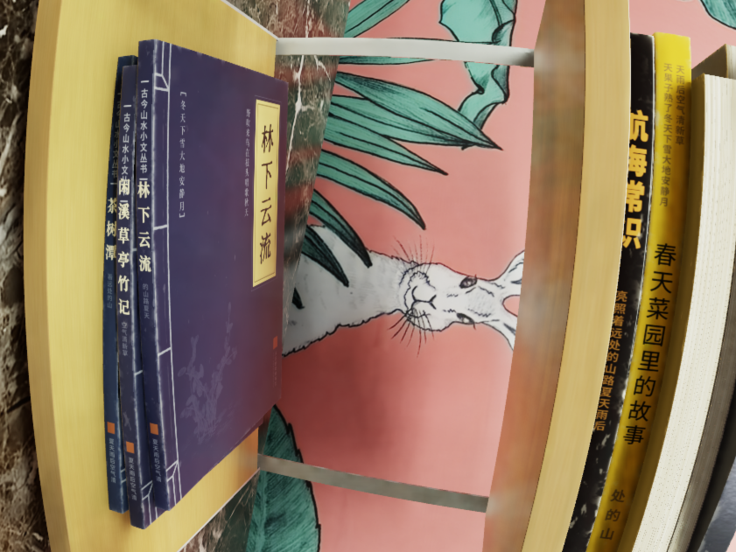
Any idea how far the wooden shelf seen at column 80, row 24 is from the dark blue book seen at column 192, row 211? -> 8.4 cm.
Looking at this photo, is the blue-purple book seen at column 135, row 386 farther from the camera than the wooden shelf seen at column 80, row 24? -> Yes.
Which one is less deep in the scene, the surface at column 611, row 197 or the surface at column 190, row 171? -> The surface at column 611, row 197.
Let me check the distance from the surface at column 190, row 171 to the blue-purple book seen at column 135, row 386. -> 8.5 cm.
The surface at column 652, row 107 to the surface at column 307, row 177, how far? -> 41.8 cm.
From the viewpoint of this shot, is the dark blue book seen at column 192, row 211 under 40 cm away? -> Yes.
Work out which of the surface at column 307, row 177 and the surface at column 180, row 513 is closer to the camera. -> The surface at column 180, row 513.
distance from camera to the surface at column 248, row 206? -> 26.5 cm.
